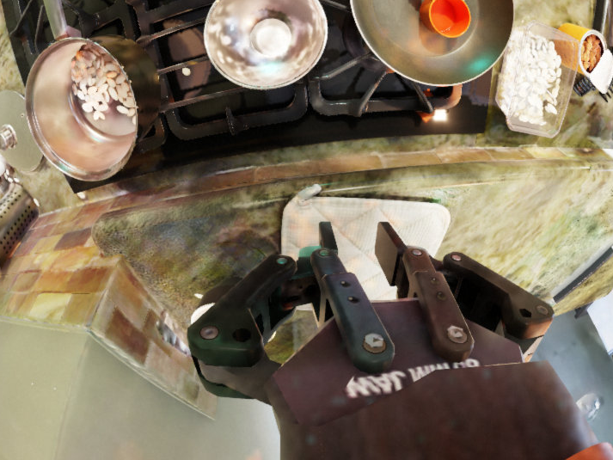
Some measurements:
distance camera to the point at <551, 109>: 13.1 inches
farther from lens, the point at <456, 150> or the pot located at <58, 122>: the point at <456, 150>
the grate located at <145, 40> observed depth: 10.8 inches
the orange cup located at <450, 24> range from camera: 10.4 inches
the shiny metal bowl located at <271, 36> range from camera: 11.3 inches
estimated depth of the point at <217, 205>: 12.4 inches
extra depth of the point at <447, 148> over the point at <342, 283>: 13.8 inches
